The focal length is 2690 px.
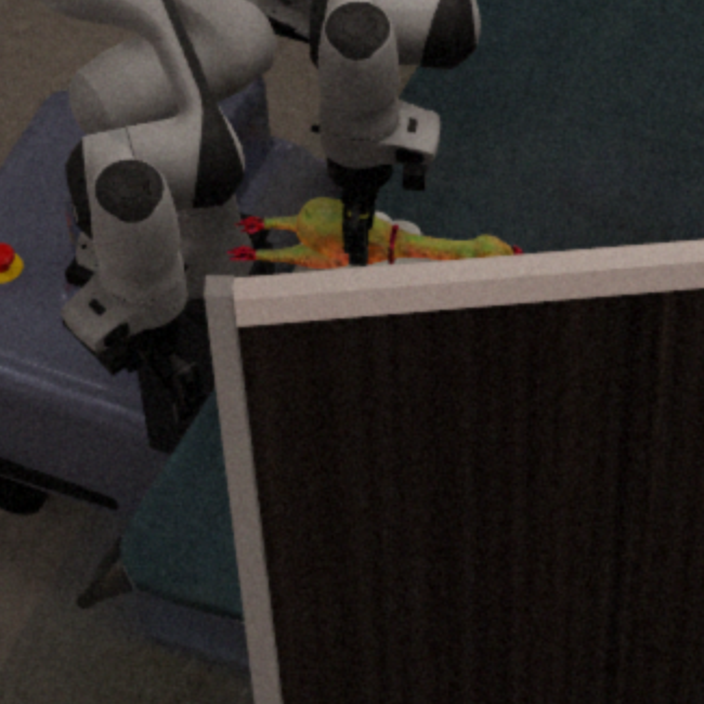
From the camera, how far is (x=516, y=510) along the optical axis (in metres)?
2.28

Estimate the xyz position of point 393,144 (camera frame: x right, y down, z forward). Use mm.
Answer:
(45, -226, 2925)

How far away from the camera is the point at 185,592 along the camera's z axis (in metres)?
3.10

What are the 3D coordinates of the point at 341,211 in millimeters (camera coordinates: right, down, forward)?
(-12, -161, 3073)

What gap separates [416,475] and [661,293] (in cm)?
28.9

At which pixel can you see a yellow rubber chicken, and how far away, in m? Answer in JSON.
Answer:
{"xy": [310, 232], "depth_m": 3.072}

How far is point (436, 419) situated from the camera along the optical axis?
218.2 cm

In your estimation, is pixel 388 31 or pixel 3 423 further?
pixel 3 423

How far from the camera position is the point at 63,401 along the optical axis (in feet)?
12.23

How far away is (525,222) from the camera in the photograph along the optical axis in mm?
3433

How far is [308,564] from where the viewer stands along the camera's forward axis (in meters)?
2.33

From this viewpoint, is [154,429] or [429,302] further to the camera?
[154,429]

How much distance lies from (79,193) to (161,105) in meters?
0.34

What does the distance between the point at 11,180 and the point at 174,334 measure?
1170 mm

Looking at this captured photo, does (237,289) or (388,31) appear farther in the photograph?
(388,31)

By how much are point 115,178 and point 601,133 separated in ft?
3.26

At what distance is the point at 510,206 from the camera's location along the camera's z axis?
3451 millimetres

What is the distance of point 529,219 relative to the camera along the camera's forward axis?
3.44 m
